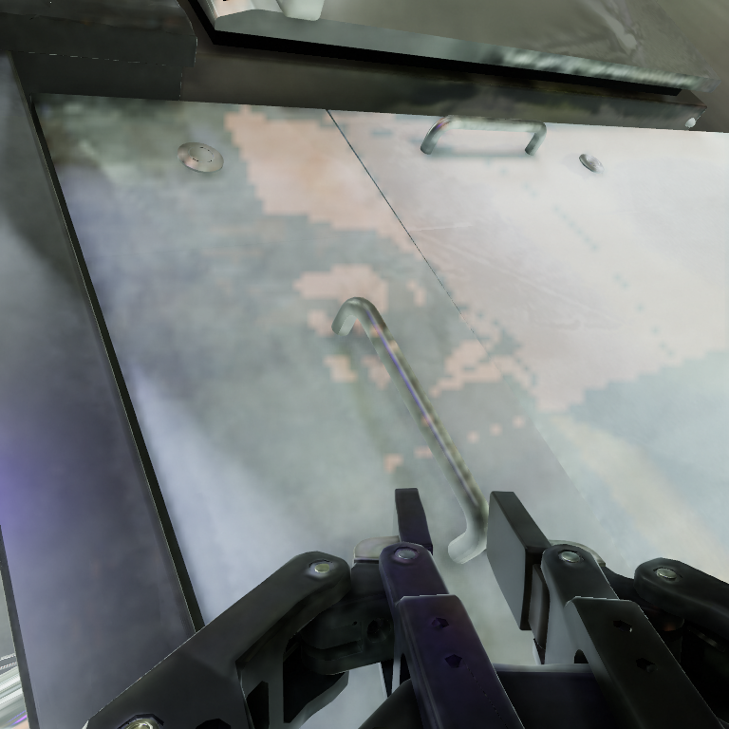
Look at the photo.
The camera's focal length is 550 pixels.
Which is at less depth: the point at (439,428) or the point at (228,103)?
the point at (439,428)
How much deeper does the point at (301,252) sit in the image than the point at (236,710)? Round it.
19 cm
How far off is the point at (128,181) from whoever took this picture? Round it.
25 cm
